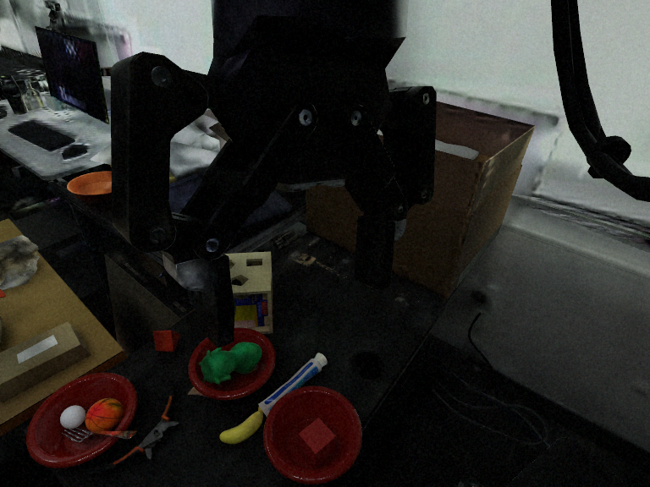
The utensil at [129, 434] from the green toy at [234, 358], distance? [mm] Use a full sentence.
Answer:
As the crow flies, the utensil at [129, 434] to the green toy at [234, 358] is 214 millimetres.
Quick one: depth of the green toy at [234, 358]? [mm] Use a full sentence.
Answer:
The camera sees the green toy at [234, 358] at a depth of 778 millimetres.
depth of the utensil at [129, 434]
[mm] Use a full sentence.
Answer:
From the lens, the utensil at [129, 434] is about 640 millimetres away.
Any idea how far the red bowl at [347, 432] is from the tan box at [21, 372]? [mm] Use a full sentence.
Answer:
The 3D distance between the red bowl at [347, 432] and the tan box at [21, 372] comes to 633 millimetres.
